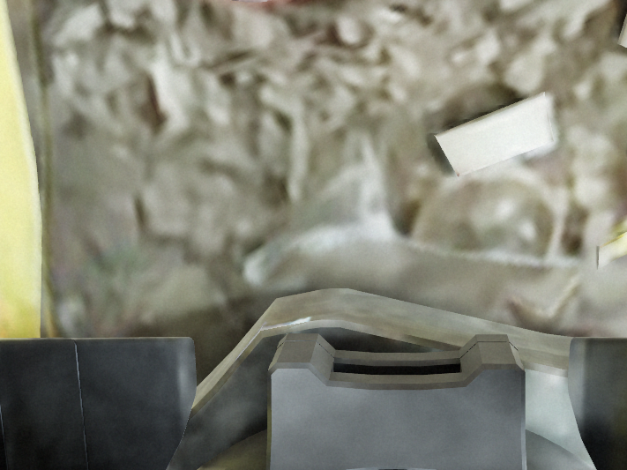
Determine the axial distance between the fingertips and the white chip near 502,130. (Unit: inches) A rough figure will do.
2 inches

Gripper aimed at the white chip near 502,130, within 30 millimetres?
no

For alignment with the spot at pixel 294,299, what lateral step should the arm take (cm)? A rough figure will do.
left: 2 centimetres

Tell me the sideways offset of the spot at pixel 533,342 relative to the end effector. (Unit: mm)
right: 31 millimetres

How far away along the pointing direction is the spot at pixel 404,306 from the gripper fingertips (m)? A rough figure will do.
0.03 metres

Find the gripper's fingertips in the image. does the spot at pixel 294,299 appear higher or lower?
higher

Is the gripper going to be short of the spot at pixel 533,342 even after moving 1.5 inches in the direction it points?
no

